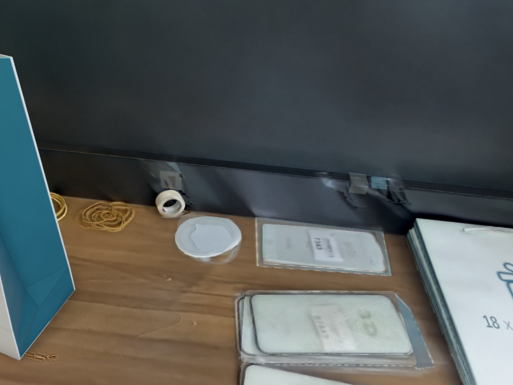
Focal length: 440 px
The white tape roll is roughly 3 cm across.
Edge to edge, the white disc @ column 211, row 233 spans 5 cm.
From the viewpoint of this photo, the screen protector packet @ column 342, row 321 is 41 cm away.
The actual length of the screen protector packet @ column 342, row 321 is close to 14 cm.
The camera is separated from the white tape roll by 52 cm.
